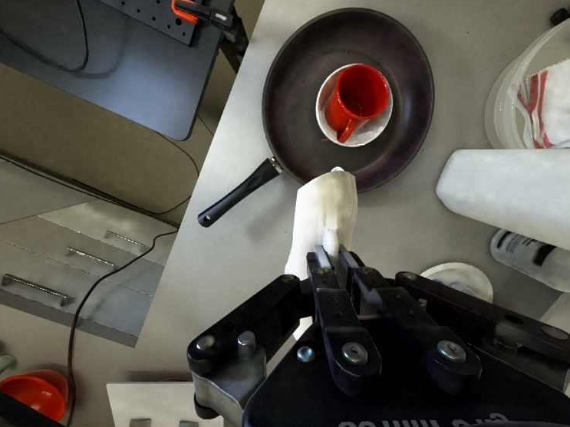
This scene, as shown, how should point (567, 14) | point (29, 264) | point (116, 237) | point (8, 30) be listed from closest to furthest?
point (8, 30)
point (567, 14)
point (29, 264)
point (116, 237)

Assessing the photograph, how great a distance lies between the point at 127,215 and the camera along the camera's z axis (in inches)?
48.73

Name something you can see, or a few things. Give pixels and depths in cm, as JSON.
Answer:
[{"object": "red cup", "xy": [352, 103], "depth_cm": 45.7}, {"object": "drawer", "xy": [59, 247], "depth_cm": 83.9}, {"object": "flat white board", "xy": [176, 413], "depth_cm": 59.8}, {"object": "round plastic container", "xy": [498, 92], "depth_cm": 43.9}, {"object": "white paper towel roll", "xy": [516, 188], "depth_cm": 34.4}]

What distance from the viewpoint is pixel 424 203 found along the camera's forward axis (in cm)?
52.6

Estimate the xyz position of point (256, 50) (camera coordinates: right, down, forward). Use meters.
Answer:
(-0.055, -0.310, 0.443)

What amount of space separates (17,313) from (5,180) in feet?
2.853

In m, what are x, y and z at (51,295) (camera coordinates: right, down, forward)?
(-0.674, 0.236, 0.664)

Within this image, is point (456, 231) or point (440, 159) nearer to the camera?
point (440, 159)

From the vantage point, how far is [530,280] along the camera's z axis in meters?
0.536

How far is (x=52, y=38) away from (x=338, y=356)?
2.070ft

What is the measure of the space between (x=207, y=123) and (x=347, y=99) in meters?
1.079

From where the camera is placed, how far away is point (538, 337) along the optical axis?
7.5 centimetres

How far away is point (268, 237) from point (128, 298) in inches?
22.98

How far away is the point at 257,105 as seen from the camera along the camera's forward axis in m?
0.467

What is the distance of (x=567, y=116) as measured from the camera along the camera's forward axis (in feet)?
1.376

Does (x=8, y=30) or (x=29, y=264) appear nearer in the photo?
(x=8, y=30)

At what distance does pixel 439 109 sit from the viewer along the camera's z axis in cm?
47.7

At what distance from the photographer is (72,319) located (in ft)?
1.994
